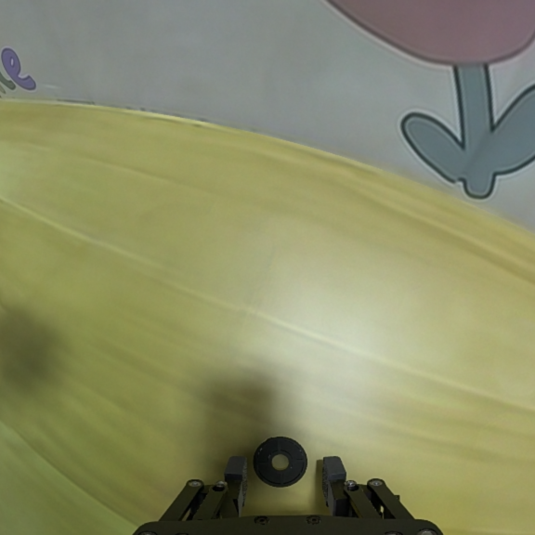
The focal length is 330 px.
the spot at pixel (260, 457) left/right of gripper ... left
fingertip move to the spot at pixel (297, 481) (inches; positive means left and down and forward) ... (-0.2, +0.3, +0.3)
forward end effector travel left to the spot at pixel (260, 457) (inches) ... 0.5
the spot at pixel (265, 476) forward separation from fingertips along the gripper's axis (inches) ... 0.4
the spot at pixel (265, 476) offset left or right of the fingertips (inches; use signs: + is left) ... +0.4
